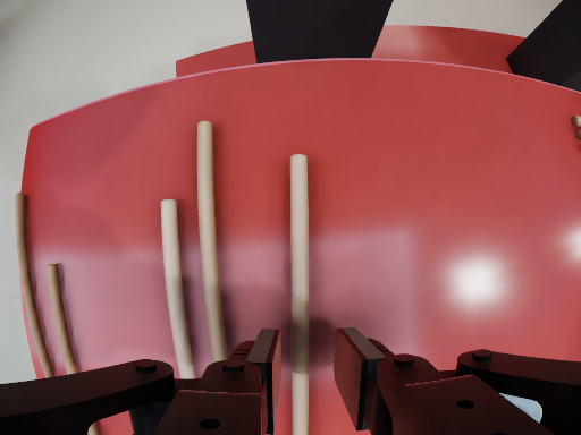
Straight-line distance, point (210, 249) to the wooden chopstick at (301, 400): seven centimetres.
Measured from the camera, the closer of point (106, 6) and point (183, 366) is point (183, 366).
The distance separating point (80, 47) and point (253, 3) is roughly one hundred forty-four centimetres.
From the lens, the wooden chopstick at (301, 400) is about ten centimetres away.
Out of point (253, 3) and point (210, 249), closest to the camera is point (210, 249).
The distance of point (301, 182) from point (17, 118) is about one hundred seventy centimetres.
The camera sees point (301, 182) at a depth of eleven centimetres.
